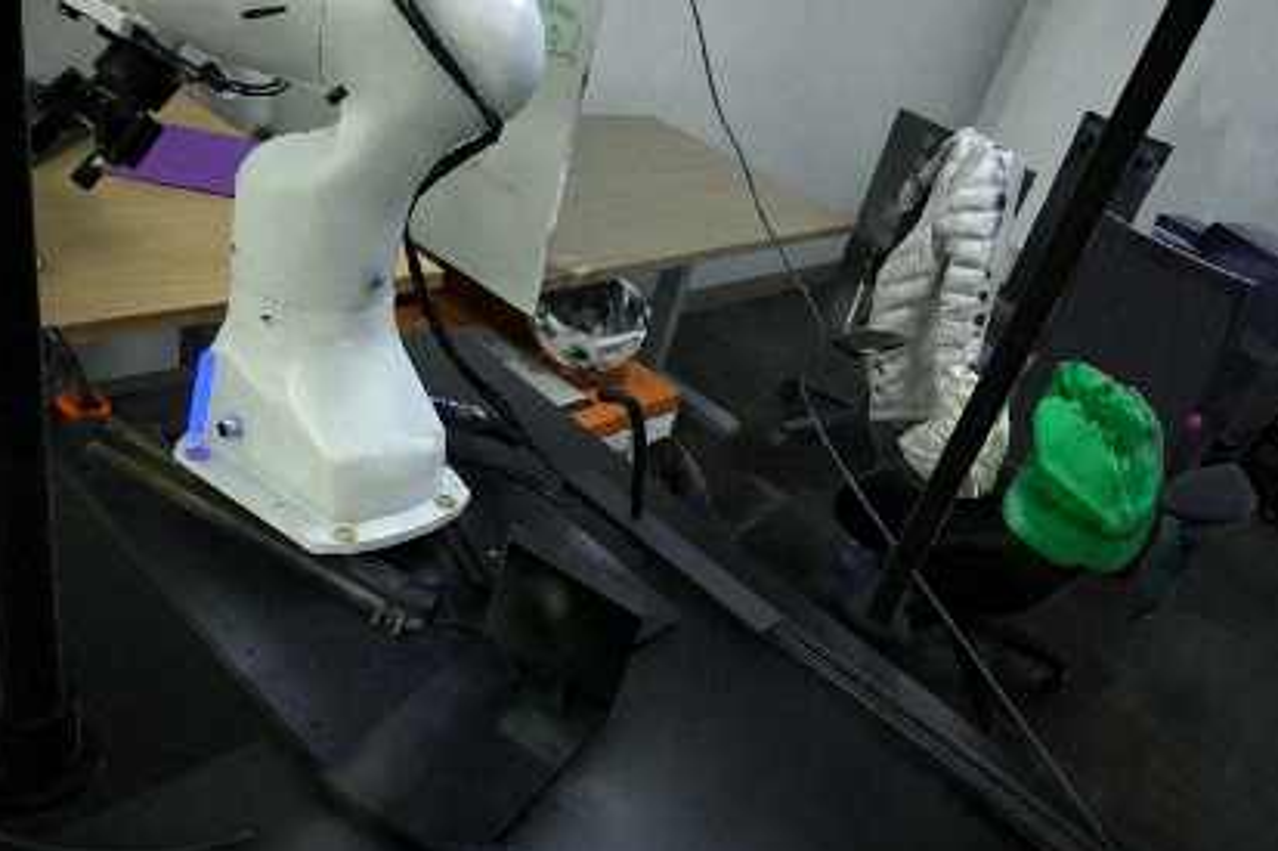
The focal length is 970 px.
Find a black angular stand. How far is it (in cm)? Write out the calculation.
Position in the image: (502, 756)
Edges: (390, 841), (599, 572)
Span in pixels = sqrt((599 - 390)^2 + (841 - 572)^2) = 341 px
Physical span ≈ 20.3 cm
Distance from the camera = focal length * physical span / span in pixels = 970 * 20.3 / 341 = 57.7 cm
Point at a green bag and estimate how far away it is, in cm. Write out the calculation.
Position in the image: (1066, 490)
Edges: (1059, 566), (1123, 386)
Span in pixels = sqrt((1123 - 1059)^2 + (566 - 386)^2) = 191 px
Physical span ≈ 37.2 cm
Distance from the camera = focal length * physical span / span in pixels = 970 * 37.2 / 191 = 188.9 cm
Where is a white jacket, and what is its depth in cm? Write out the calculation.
Position in the image: (942, 311)
Edges: (899, 420), (978, 133)
Span in pixels = sqrt((978 - 899)^2 + (420 - 133)^2) = 298 px
Physical span ≈ 72.6 cm
Distance from the camera = focal length * physical span / span in pixels = 970 * 72.6 / 298 = 236.3 cm
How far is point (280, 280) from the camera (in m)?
0.666
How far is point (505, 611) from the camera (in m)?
0.699
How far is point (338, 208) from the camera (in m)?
0.646
